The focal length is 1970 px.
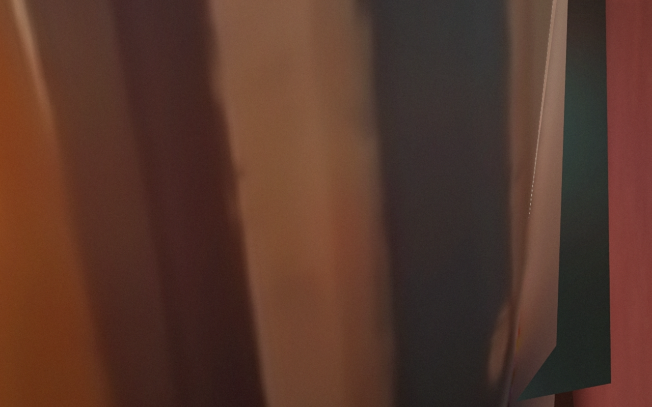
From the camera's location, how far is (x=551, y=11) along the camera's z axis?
0.46 m

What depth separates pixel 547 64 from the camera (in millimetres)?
468

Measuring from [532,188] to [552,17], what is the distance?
5.1 cm

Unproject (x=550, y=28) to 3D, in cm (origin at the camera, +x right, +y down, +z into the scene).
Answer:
(5.3, -4.2, 46.5)

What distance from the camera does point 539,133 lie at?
0.48 meters

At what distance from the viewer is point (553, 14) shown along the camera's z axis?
458 millimetres

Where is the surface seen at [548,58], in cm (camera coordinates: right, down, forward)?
(5.3, -3.4, 46.5)

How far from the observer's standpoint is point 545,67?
472mm

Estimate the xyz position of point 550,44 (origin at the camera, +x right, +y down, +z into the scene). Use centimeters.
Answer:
(5.3, -3.8, 46.2)

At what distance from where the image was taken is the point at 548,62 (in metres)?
0.47

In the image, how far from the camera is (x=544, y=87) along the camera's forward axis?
473mm

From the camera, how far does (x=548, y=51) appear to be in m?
0.47

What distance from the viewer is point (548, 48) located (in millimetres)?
466
